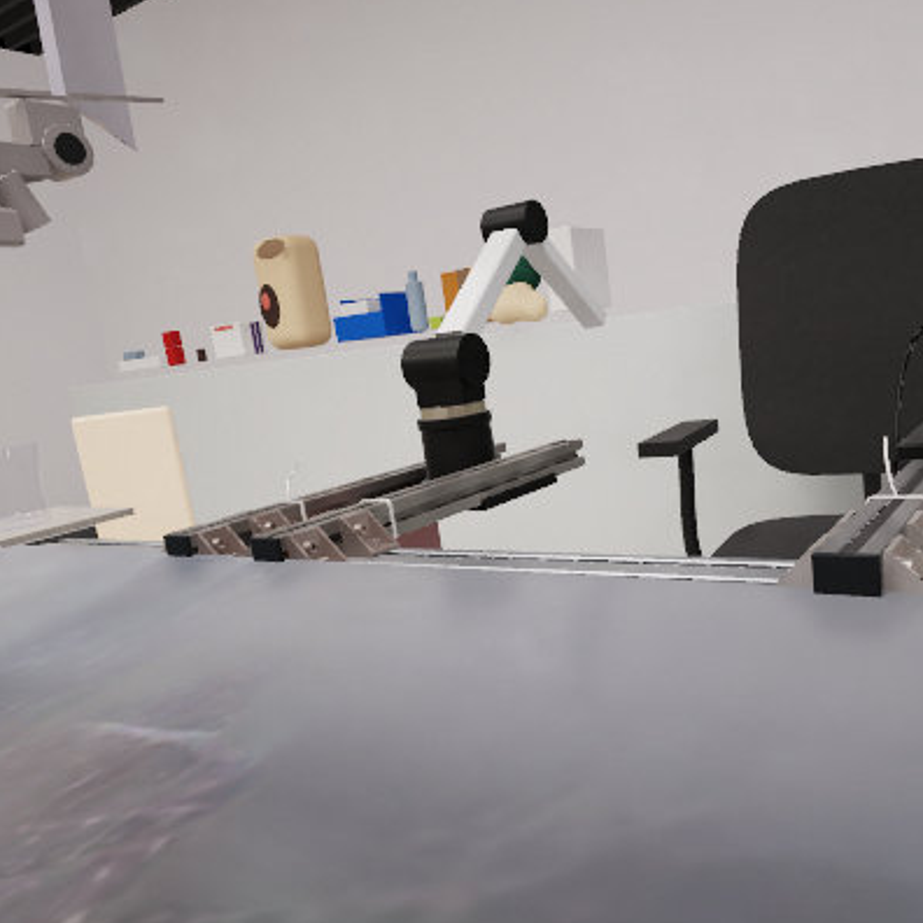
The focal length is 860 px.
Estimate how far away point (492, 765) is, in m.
0.28
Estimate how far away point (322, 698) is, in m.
0.35
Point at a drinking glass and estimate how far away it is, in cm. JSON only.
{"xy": [3, 495], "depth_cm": 89.2}
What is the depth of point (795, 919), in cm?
19.1
